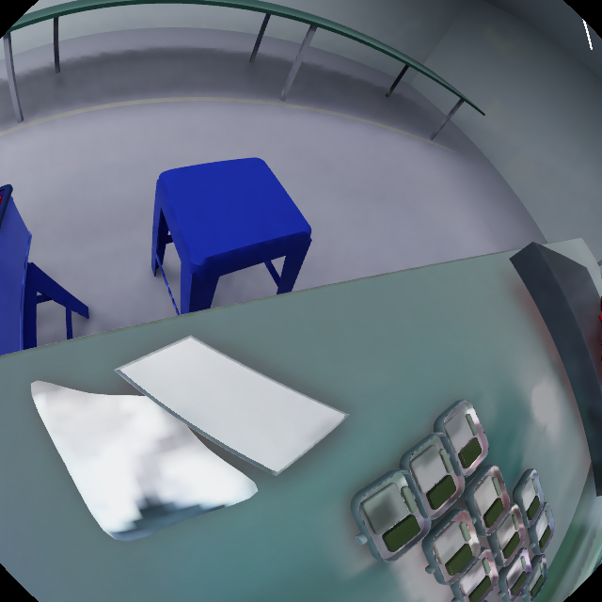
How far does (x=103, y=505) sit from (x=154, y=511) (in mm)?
24

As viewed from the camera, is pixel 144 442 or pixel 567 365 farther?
pixel 567 365

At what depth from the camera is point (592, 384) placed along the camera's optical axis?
196mm

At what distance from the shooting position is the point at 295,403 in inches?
4.56

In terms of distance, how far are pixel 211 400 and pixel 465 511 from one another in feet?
0.544

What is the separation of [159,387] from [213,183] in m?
0.549

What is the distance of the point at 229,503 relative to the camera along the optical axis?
9.8 centimetres

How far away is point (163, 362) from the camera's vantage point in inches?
4.05

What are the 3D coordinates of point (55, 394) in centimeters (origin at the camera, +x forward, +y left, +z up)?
(8.5, 11.2, -4.3)

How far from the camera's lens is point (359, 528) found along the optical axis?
102 millimetres

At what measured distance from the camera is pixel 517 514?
0.120m

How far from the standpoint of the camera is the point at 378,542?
9.9cm

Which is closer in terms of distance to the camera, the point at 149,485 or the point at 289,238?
the point at 149,485

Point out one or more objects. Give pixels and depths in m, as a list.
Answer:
- stool [232,228]: 0.510 m
- white rectangular sheet [238,394]: 0.109 m

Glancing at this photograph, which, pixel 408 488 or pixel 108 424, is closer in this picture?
pixel 108 424

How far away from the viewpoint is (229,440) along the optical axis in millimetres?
99

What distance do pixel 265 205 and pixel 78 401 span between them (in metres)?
0.540

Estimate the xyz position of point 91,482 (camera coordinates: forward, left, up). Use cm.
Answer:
(7.5, 8.9, -7.7)
